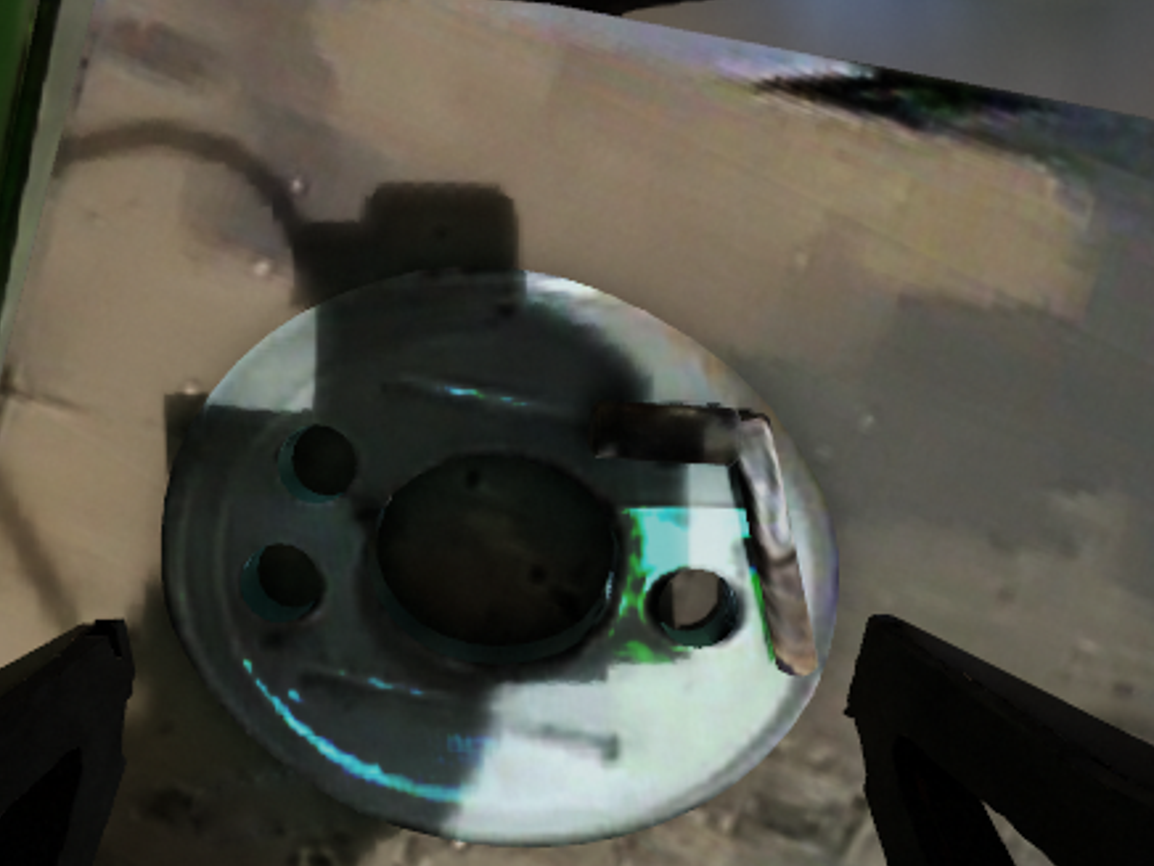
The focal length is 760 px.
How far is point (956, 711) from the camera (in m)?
0.074
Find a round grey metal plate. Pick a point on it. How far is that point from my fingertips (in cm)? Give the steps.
Where the fingertips would meet: at (492, 662), depth ~ 9.5 cm
Round grey metal plate: at (472, 342), depth ~ 22.1 cm
Forward = object depth - fingertip depth = 22.1 - 9.5 = 12.6 cm
Right of the fingertips ~ -0.6 cm
Down from the fingertips ~ -4.5 cm
Distance = sqrt(forward**2 + right**2 + down**2) = sqrt(12.6**2 + (-0.6)**2 + (-4.5)**2) = 13.4 cm
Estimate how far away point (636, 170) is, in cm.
23.6
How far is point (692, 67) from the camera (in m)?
0.236
